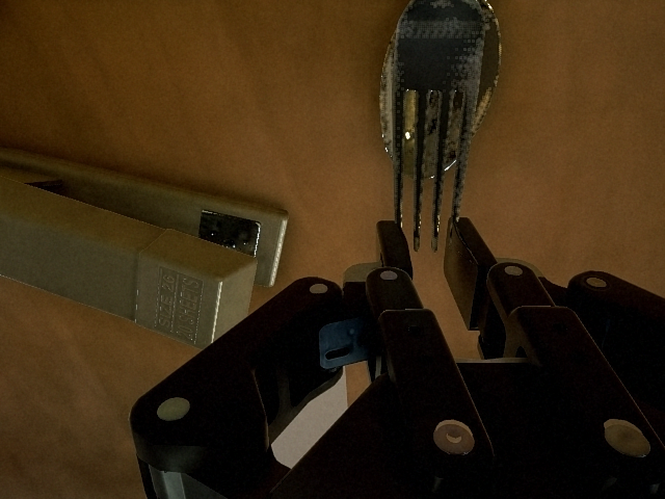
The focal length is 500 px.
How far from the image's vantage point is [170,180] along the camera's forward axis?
207 mm

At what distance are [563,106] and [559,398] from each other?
14.3 centimetres

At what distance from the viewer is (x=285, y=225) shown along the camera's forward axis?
208 mm

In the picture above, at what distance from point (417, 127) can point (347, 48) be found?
1.95 inches

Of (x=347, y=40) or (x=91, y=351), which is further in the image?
(x=91, y=351)

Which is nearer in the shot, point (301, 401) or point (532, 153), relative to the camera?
point (301, 401)

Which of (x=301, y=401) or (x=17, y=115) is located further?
(x=17, y=115)

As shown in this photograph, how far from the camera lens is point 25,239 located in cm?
16.9

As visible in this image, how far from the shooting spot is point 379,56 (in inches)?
7.21

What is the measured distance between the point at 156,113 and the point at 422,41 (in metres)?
0.11

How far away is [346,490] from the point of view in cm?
7.3

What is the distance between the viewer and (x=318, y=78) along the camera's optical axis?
0.19 metres

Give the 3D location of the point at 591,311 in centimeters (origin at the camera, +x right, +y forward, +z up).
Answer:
(6.1, 11.8, -1.5)

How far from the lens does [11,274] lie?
0.18m

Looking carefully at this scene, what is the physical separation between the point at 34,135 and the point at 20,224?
0.05 meters

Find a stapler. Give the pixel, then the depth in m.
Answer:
(161, 258), 0.161 m

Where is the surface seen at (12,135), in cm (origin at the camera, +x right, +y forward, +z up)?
(-12.9, 20.0, 4.6)

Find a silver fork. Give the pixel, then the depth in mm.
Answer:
[450, 45], 145 mm

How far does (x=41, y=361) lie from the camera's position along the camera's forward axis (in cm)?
25.2
